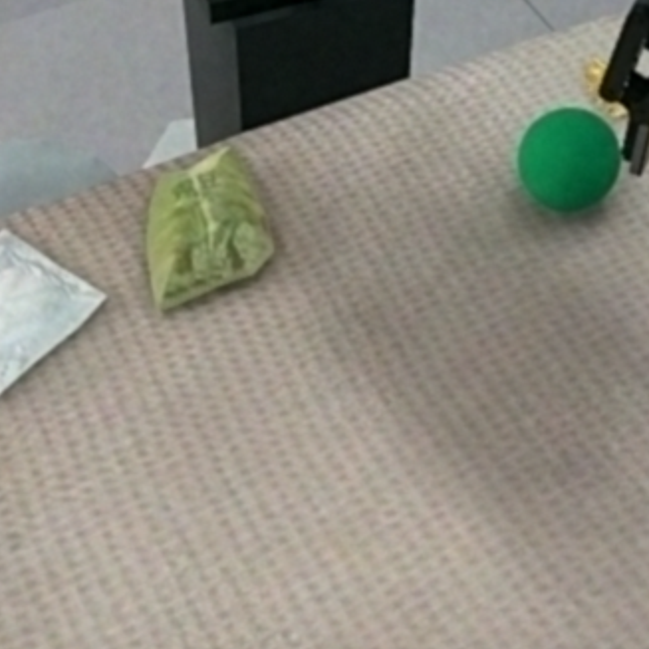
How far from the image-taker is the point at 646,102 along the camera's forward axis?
719mm

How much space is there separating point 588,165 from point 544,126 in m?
0.037

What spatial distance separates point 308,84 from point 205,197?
0.815 ft

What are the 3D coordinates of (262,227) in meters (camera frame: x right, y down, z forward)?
(-0.038, -0.060, 0.878)

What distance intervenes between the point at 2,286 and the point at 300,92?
0.334 metres

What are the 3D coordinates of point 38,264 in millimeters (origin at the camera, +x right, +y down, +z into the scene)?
(-172, -36, 868)

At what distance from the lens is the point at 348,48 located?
1.076 m

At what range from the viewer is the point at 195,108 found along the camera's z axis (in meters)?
1.243

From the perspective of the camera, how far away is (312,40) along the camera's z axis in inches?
41.61

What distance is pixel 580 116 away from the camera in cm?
86.7

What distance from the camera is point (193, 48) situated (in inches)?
46.39

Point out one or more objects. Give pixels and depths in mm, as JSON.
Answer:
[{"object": "green ball", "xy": [576, 149], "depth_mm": 856}, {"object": "yellow green packet", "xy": [211, 249], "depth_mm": 855}]

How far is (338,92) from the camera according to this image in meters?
1.105

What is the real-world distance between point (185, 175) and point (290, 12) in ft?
0.681

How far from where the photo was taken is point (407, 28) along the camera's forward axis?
1083 millimetres
